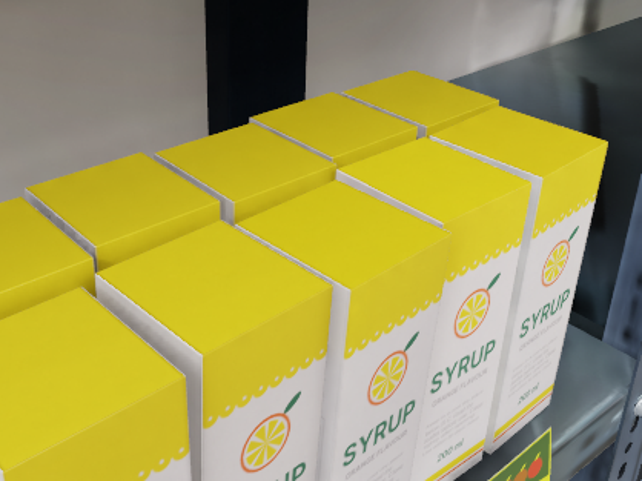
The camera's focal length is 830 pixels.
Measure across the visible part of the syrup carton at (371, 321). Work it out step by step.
Actual span ≈ 13.0 cm
Opposite edges: (328, 183), (414, 456)
Span in pixels = sqrt((414 - 328)^2 + (456 - 183)^2) = 286 px
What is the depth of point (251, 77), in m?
0.706
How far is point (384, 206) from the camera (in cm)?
33.7
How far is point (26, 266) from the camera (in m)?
0.298
